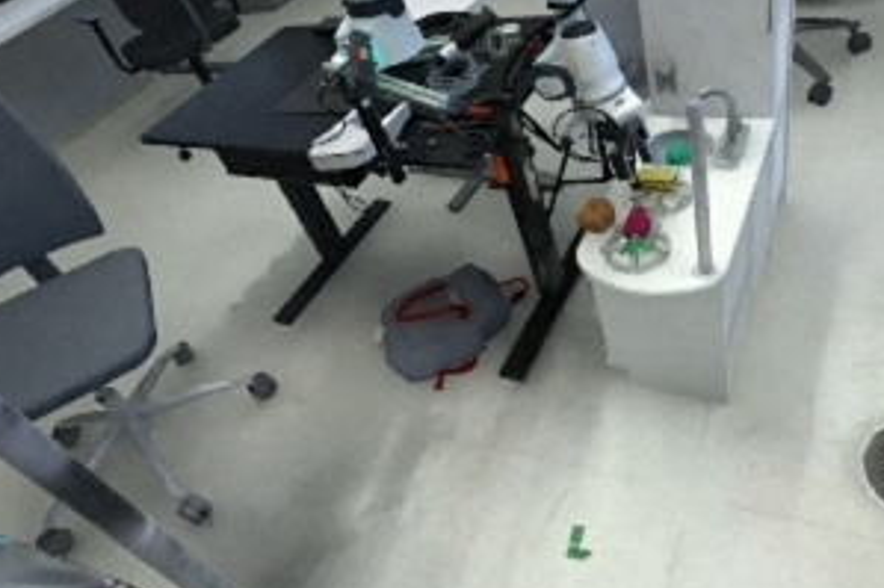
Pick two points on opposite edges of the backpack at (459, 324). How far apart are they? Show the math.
Real span: about 29.1 cm
Endpoints: (412, 289), (490, 348)
Apparent span = sqrt((490 - 412)^2 + (348 - 289)^2) = 98 px
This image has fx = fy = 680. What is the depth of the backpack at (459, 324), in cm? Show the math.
Depth = focal length * real span / apparent span = 680 * 29.1 / 98 = 201.9 cm
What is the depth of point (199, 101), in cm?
177.7
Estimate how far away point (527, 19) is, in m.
1.656
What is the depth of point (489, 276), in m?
2.004
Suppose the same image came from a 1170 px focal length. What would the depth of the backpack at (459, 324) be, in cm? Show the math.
Depth = focal length * real span / apparent span = 1170 * 29.1 / 98 = 347.4 cm
